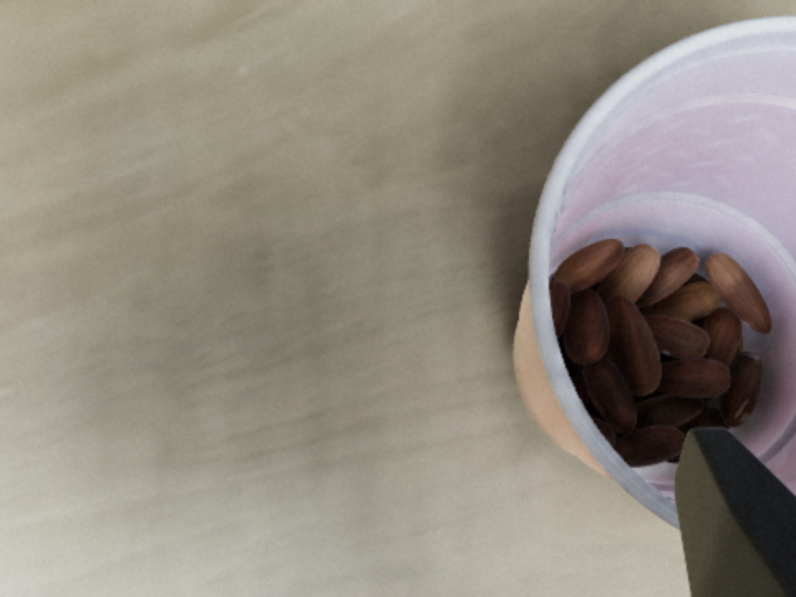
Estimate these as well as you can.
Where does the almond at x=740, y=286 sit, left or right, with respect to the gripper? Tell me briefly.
Looks like right.
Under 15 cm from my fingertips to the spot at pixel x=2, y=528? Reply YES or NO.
NO
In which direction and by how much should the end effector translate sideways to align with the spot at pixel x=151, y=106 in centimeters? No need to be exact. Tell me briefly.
Maybe 4 cm left.
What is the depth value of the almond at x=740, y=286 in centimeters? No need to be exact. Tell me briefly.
Maybe 30 cm.
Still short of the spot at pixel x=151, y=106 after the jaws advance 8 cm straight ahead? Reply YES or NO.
YES
